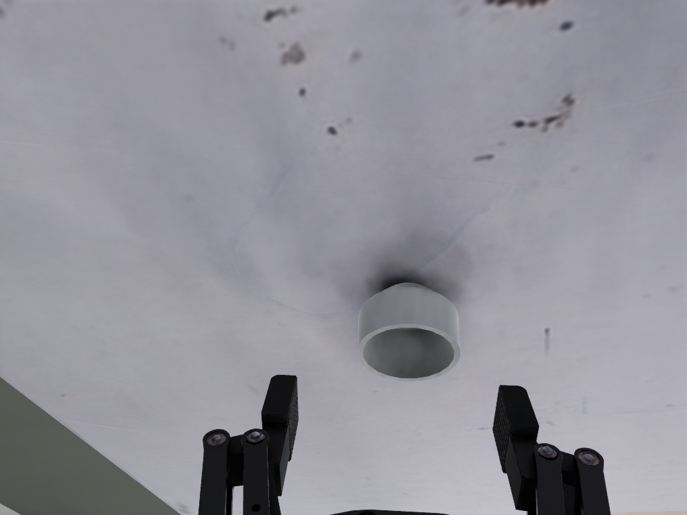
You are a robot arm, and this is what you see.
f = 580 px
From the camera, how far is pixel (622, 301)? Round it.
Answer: About 20 cm
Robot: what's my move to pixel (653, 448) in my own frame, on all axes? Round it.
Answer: Right by 12 cm, then down by 8 cm, then forward by 7 cm
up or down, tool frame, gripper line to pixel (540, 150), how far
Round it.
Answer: Up by 8 cm
